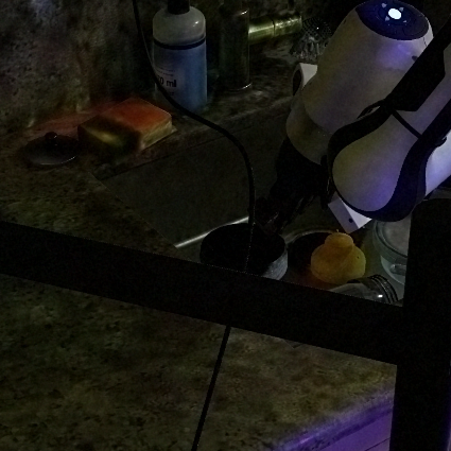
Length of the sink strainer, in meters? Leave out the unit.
0.07
